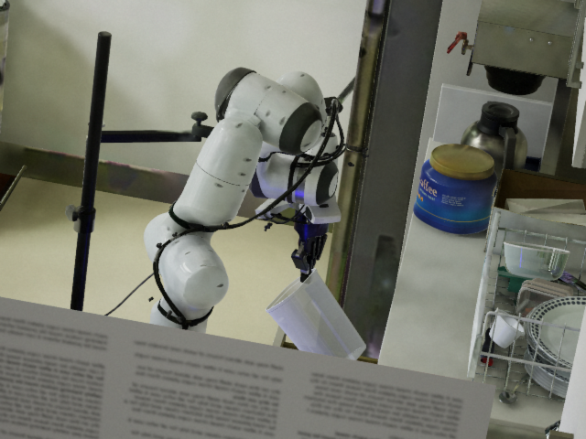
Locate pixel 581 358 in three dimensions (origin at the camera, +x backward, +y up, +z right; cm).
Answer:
(-279.9, -18.7, 38.9)

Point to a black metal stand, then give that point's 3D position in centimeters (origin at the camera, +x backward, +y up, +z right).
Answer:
(90,173), at (-414.8, 9.2, -40.5)

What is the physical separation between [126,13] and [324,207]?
207.4cm

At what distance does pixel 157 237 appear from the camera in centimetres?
395.3

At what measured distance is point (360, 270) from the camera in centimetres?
547.0

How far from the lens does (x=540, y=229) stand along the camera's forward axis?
15.184 feet

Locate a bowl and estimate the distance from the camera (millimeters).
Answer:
[547, 260], 4460 millimeters

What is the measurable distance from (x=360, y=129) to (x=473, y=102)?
0.328m

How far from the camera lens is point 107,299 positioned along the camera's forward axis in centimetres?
596.3

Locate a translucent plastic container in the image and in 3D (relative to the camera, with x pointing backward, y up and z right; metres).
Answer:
(310, 315), at (-4.362, -0.203, 0.037)

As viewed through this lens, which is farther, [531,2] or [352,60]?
[352,60]

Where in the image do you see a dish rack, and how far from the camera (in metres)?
(477, 341), 4.104 metres

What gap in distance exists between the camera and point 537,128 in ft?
16.800

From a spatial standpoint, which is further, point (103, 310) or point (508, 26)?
point (103, 310)

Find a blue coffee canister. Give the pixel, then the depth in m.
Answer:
(452, 182), 4.697 m

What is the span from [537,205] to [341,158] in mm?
1724

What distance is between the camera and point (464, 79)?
5111mm

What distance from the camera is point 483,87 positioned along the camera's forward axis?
201.28 inches

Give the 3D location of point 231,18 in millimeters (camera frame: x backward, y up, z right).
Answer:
(-6209, 601, -185)

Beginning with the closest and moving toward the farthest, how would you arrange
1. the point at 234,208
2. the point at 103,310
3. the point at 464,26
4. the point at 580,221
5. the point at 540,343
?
the point at 234,208 → the point at 540,343 → the point at 580,221 → the point at 464,26 → the point at 103,310

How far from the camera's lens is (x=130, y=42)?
6296mm

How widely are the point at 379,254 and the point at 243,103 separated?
5.295 ft
